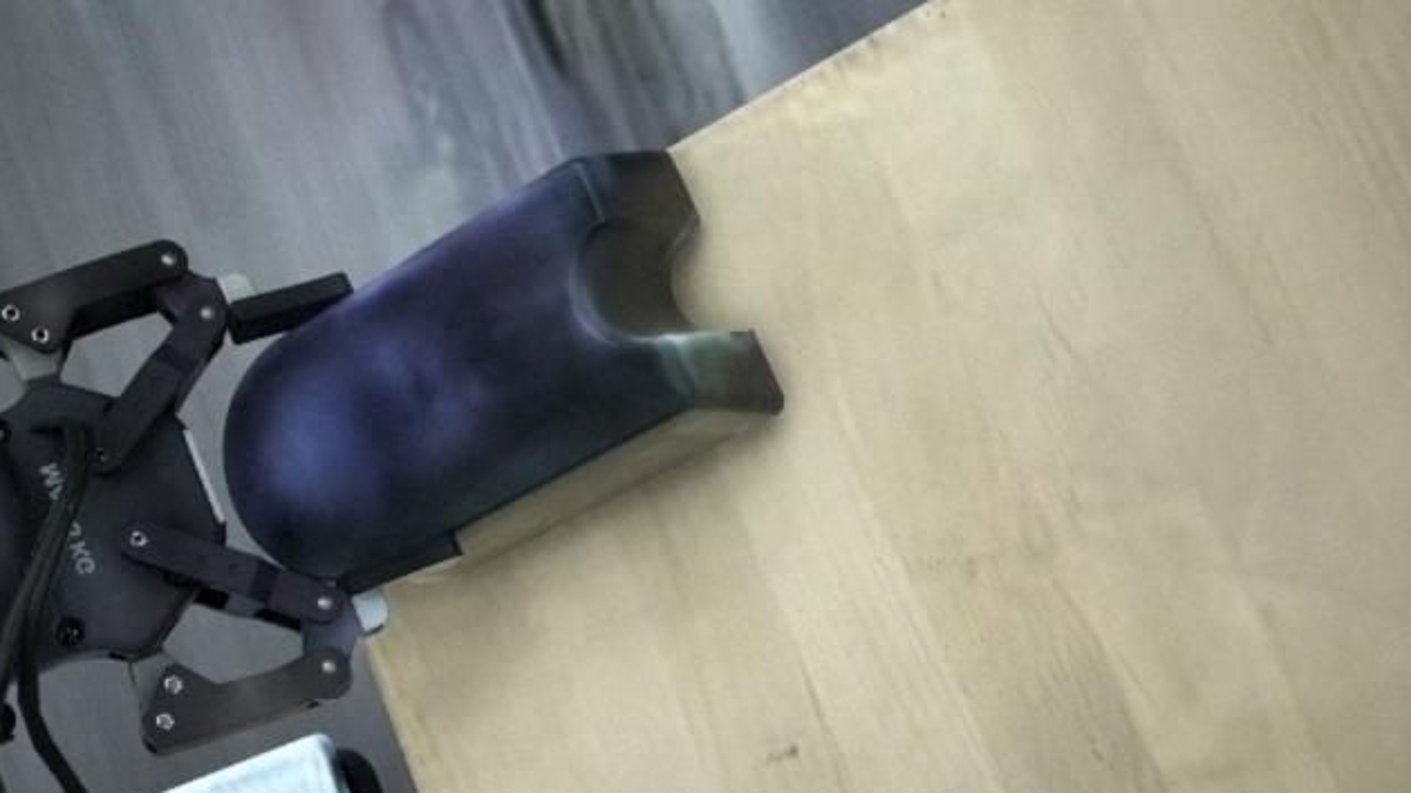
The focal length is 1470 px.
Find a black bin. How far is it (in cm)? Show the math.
Position in the image: (482, 393)
Opposite edges: (235, 510), (671, 288)
Size in pixels = √((671 - 235)² + (510 - 288)²) = 489 px
Actual size ≈ 15.8 cm
Distance = focal length × actual size / size in pixels = 1470 × 15.8 / 489 = 47.5 cm
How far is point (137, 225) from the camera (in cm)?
164.3
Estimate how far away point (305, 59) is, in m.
1.54
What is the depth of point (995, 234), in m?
0.44
